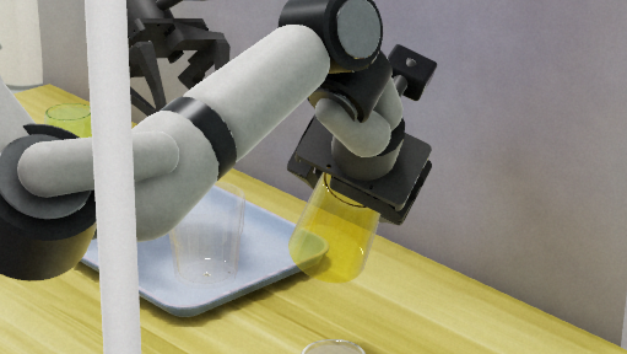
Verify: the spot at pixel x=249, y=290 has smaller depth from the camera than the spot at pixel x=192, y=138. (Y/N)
N

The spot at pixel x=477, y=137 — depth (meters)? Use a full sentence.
The spot at pixel x=477, y=137 lies at roughly 1.56 m from the camera.

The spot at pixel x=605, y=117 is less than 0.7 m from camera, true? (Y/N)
N

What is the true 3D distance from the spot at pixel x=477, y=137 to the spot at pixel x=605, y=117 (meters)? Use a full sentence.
The distance from the spot at pixel x=477, y=137 to the spot at pixel x=605, y=117 is 0.17 m.

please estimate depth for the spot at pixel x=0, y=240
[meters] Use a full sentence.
Looking through the camera, the spot at pixel x=0, y=240 is about 1.01 m away.

